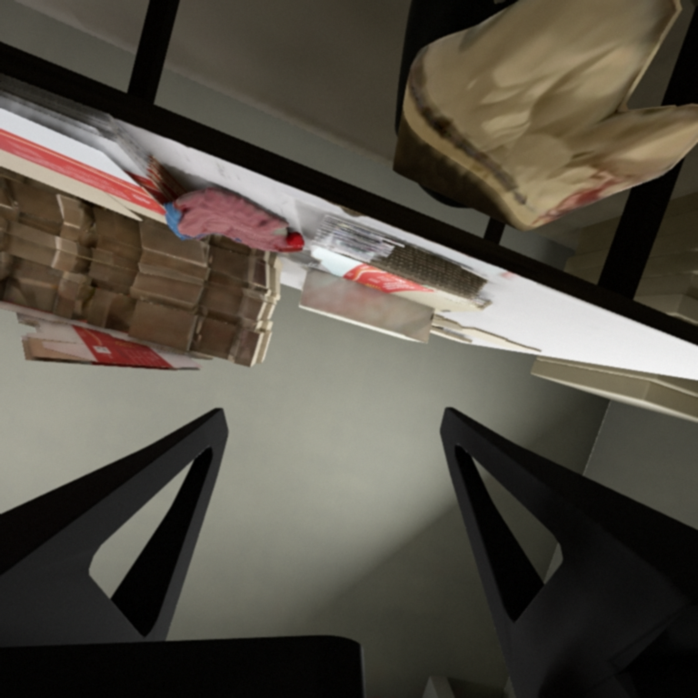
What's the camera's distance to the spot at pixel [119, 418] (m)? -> ~1.6 m
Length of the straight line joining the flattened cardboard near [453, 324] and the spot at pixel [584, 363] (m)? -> ~1.1 m
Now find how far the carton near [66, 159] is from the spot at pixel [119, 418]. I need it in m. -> ~1.7 m
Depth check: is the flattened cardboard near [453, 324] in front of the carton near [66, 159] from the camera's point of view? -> nope
